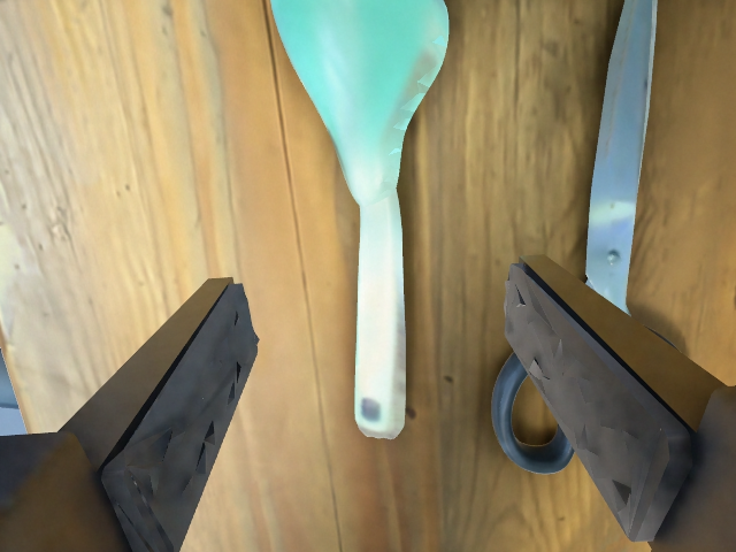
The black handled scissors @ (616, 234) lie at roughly 4.8 inches from the camera.
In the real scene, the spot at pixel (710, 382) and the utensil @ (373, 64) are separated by 3.6 inches, point to point.
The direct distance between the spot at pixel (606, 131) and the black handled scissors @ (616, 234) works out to 1.2 inches.
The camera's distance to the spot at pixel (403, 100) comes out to 3.8 inches.
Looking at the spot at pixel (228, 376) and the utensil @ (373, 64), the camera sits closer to the spot at pixel (228, 376).
